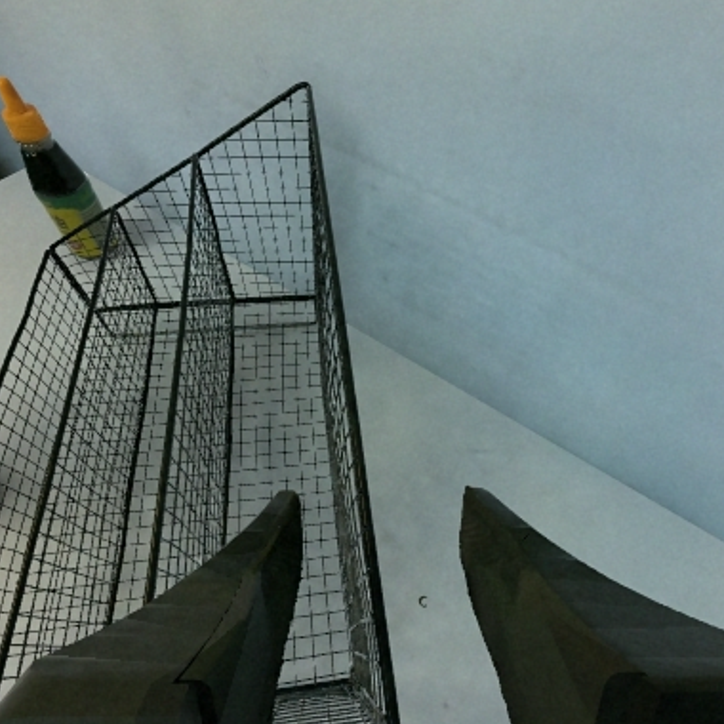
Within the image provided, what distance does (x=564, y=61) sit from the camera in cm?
23.3

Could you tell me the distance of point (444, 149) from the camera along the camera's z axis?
29.9 centimetres

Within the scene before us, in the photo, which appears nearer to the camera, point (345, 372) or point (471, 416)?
point (345, 372)

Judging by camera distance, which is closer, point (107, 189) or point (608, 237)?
point (608, 237)

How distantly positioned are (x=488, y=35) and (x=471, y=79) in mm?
21

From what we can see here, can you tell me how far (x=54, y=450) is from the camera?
230mm

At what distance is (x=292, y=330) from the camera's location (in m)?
0.489

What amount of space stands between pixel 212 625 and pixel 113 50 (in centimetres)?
53.6

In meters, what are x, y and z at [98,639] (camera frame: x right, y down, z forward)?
(-0.035, 0.037, 0.053)

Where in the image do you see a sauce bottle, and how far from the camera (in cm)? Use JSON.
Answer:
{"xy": [52, 174], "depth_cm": 45.1}

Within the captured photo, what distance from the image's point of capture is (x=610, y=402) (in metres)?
0.351

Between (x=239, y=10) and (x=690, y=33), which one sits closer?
(x=690, y=33)

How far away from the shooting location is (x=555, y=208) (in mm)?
281

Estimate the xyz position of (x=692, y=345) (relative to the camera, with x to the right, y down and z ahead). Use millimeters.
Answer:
(216, -8, 283)

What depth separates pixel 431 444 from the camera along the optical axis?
415 millimetres

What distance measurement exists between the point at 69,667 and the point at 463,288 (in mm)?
354

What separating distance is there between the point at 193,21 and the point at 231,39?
0.127 ft

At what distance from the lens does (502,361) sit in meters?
0.394
